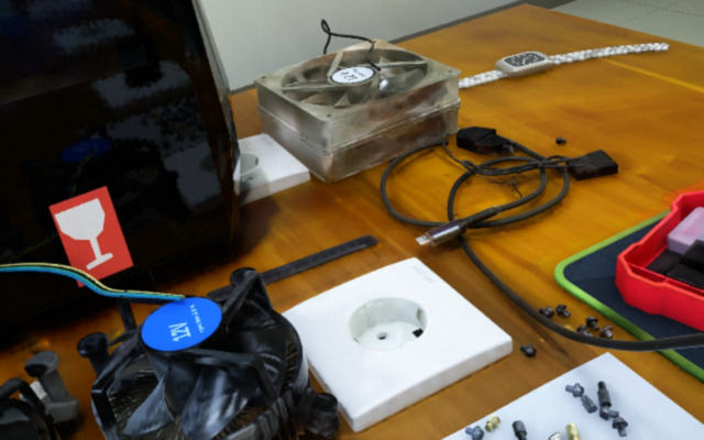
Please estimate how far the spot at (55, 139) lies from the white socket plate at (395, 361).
Close to 195 mm.
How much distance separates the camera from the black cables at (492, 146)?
Looks like 485 mm.
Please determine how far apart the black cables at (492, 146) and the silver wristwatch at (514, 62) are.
Looks like 163 mm.
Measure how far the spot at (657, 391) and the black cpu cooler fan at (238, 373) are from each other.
They're about 174 mm apart.
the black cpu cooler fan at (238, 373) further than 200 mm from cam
yes
